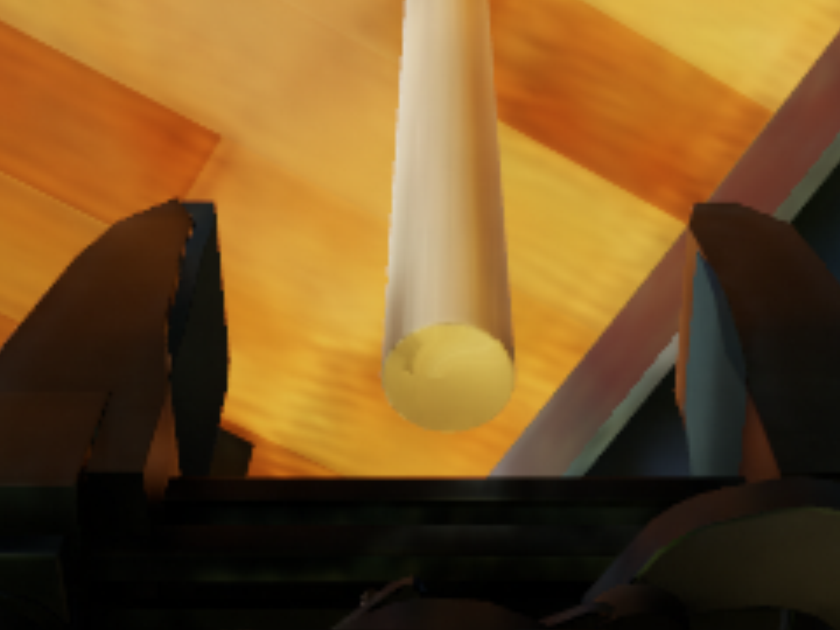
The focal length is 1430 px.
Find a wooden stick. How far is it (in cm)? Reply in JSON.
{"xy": [453, 285], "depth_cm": 16.2}
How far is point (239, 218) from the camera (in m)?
0.285
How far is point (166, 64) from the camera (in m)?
0.270
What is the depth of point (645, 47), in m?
0.270
